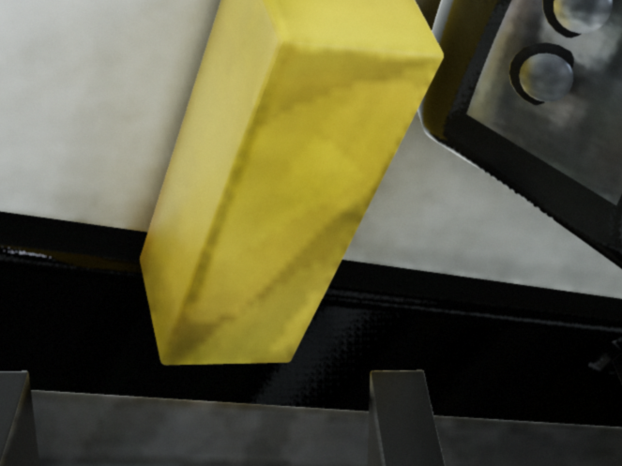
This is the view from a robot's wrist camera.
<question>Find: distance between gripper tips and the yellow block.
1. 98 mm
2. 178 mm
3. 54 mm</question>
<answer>3.</answer>
